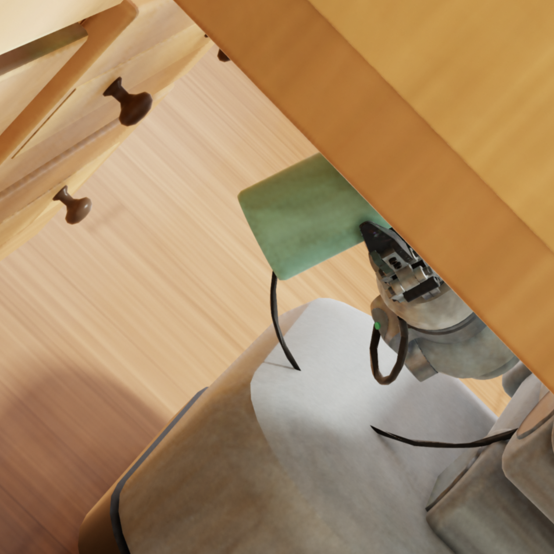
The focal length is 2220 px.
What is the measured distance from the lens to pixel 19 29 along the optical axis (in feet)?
3.238

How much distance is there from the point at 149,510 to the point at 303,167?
1.587ft

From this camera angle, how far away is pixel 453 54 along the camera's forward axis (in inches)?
50.64

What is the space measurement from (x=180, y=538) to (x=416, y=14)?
0.604m

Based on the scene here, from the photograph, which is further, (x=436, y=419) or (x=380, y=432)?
(x=436, y=419)

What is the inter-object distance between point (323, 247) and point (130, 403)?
3.059 feet

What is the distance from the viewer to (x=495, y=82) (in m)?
1.281

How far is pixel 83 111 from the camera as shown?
5.045ft

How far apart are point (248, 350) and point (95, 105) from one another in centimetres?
51.7

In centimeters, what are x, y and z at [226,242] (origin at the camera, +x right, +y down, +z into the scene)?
(-6.7, -4.5, 294.1)

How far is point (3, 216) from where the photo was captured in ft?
5.546

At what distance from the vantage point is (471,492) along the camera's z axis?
70.57 inches

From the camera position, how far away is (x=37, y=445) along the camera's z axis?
80.92 inches

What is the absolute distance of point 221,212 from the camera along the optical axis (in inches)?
119.11

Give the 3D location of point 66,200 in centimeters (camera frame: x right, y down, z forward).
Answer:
(-18.4, -6.7, 194.7)

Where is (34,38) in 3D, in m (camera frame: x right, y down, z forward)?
(-0.115, -0.113, 1.050)

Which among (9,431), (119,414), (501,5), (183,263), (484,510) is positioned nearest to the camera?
(501,5)

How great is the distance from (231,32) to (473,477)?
597 millimetres

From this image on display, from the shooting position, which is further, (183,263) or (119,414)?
(183,263)

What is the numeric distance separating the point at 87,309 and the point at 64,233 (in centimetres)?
15.1

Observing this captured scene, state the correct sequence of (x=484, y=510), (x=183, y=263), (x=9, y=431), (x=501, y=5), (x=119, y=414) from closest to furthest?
(x=501, y=5), (x=484, y=510), (x=9, y=431), (x=119, y=414), (x=183, y=263)

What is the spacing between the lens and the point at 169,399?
2380mm

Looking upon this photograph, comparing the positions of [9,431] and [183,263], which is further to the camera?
[183,263]
